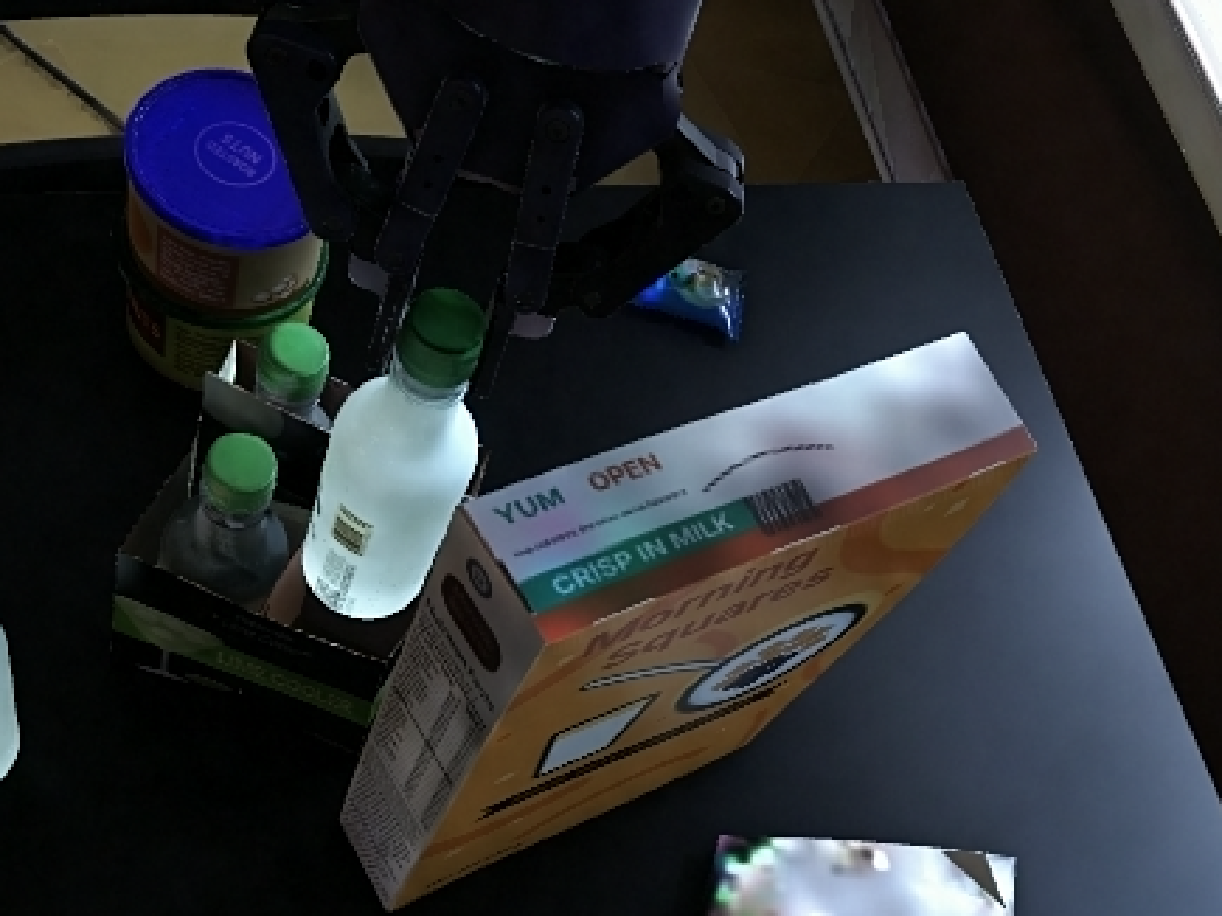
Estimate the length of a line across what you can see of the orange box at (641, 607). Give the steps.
Actual size ≈ 25.7 cm
Endpoints: (368, 734), (1025, 430)
Apparent size = √((1025 - 368)² + (734 - 430)²) = 724 px
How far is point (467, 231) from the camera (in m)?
0.84
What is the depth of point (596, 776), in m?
0.64
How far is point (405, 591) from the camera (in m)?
0.58
